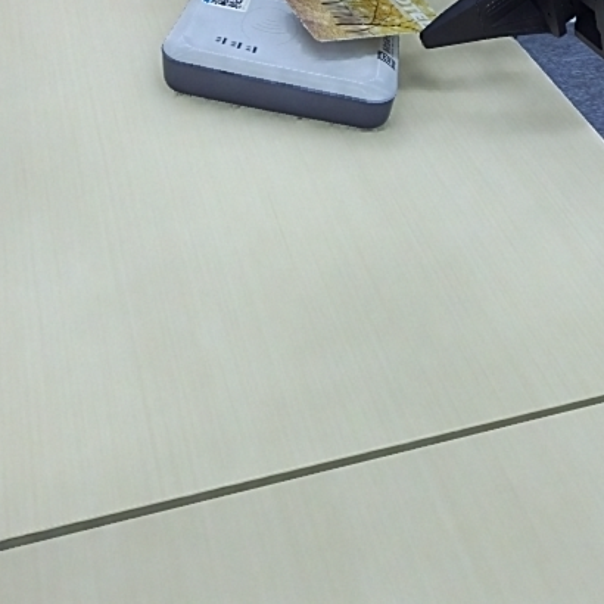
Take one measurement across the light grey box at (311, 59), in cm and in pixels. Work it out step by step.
Actual size ≈ 12.4 cm
Edge pixels: (171, 32), (397, 77)
Size in the image = √((397 − 171)² + (77 − 32)²) = 230 px
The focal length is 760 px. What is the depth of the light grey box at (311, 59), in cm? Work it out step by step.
Depth = focal length × actual size / size in the image = 760 × 12.4 / 230 = 41.0 cm
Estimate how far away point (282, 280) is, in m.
0.331
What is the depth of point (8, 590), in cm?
22.7
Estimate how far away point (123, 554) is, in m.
0.239
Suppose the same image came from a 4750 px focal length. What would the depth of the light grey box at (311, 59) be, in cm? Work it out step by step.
Depth = focal length × actual size / size in the image = 4750 × 12.4 / 230 = 256.1 cm
